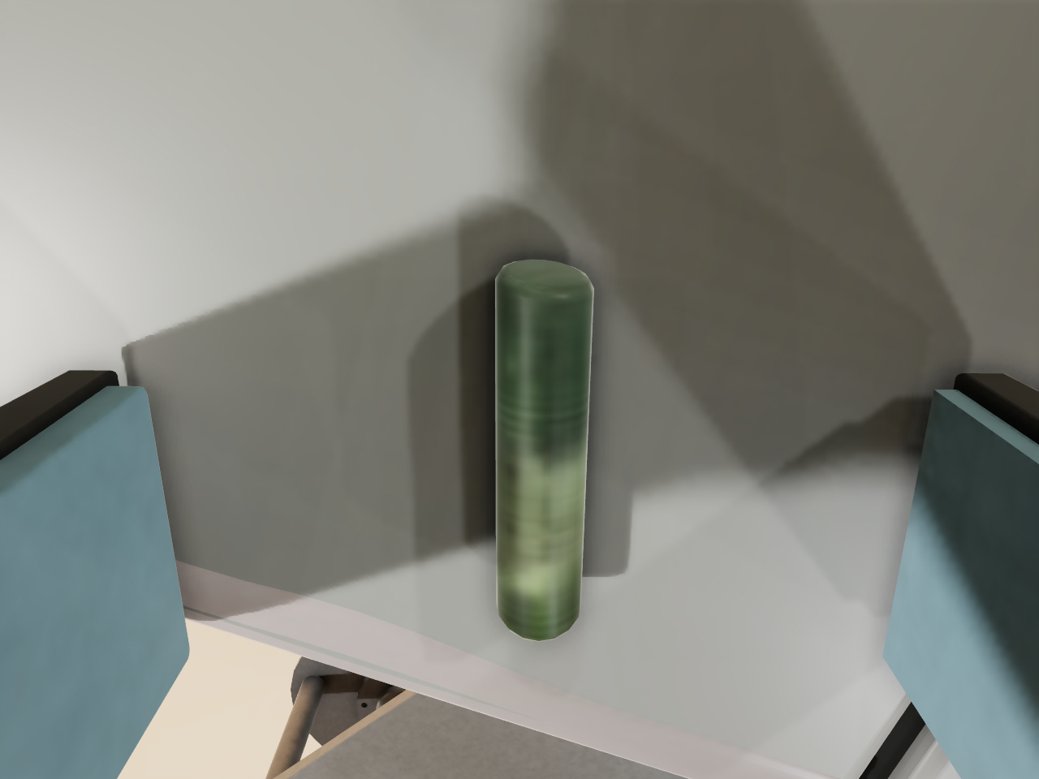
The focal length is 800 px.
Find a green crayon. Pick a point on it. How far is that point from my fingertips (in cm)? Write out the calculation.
Where the fingertips would meet: at (535, 529), depth ≈ 7.4 cm
Green crayon: at (549, 584), depth ≈ 7.2 cm
Forward = object depth - fingertip depth = 7.2 - 7.4 = -0.2 cm
Right of the fingertips ≈ 0.1 cm
Down from the fingertips ≈ 0.5 cm
Distance = √(forward² + right² + down²) = √((-0.2)² + 0.1² + 0.5²) = 0.5 cm
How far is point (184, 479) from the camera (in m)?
0.078
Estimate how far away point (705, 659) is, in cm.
8.5
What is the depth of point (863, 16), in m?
0.063
